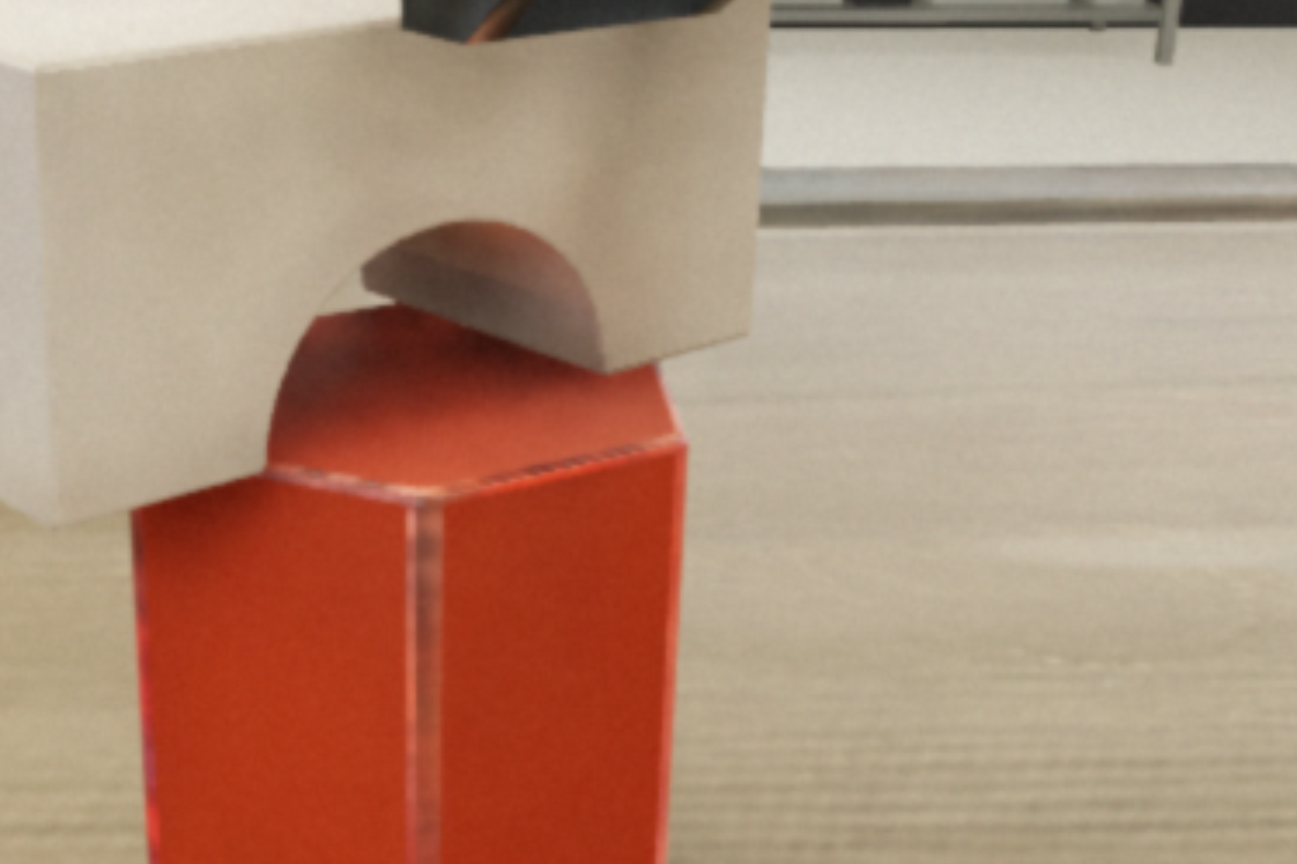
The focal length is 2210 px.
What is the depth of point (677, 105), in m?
0.160
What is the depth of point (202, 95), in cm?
13.3
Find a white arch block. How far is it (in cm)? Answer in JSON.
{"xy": [12, 248], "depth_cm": 13.1}
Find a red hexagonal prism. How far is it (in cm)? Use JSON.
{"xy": [338, 765], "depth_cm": 15.3}
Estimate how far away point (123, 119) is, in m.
0.130
